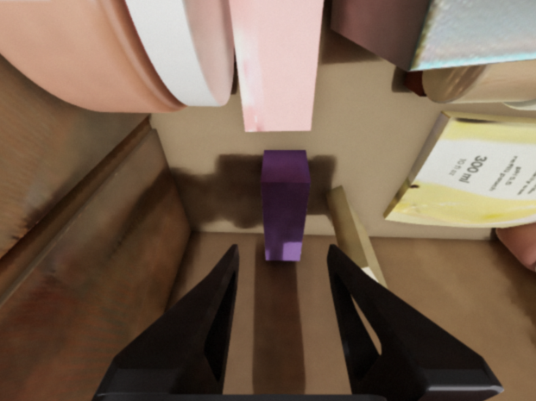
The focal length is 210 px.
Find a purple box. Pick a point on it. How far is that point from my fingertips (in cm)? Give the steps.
Where the fingertips would meet: at (283, 251), depth ≈ 13.0 cm
Purple box: at (283, 220), depth ≈ 18.7 cm
Ahead = object depth − fingertip depth = 18.7 − 13.0 = 5.7 cm
Right of the fingertips ≈ 0.3 cm
Down from the fingertips ≈ -1.4 cm
Straight-line distance = √(ahead² + right² + down²) = √(5.7² + 0.3² + (-1.4)²) = 5.9 cm
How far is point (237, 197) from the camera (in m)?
0.234
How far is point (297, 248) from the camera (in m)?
0.216
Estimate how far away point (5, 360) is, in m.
0.082
